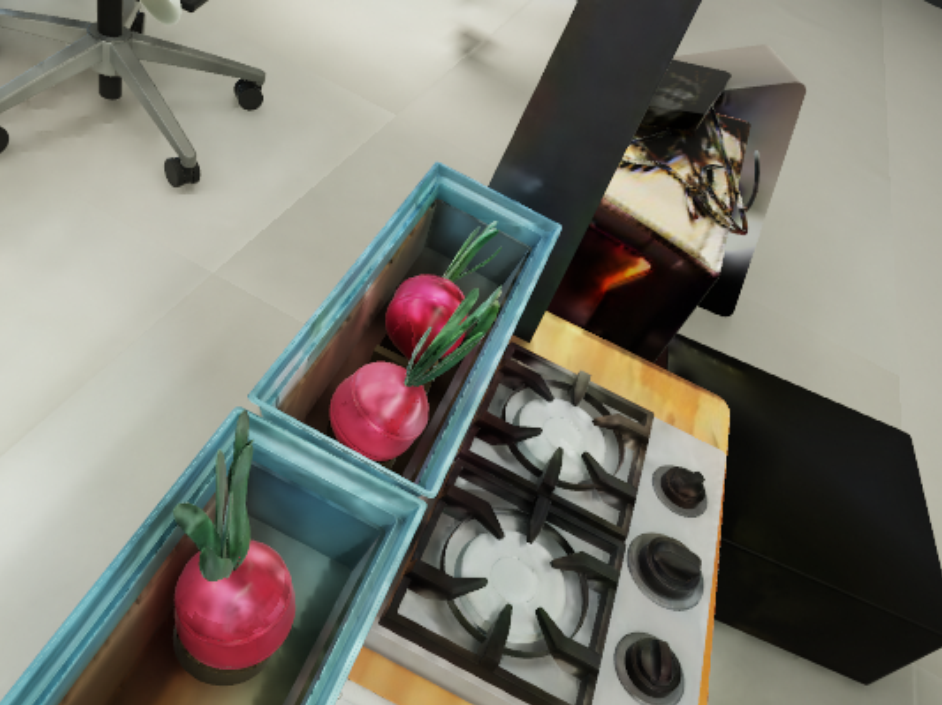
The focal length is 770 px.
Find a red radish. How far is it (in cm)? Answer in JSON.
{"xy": [235, 615], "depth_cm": 30.4}
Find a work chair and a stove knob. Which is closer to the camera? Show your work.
Work chair: at (115, 52), depth ≈ 156.6 cm
Stove knob: at (674, 485), depth ≈ 60.4 cm
Depths: 60.4 < 156.6
Answer: stove knob
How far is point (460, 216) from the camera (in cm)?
56.0
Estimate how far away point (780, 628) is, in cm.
121.2
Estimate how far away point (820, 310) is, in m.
1.969
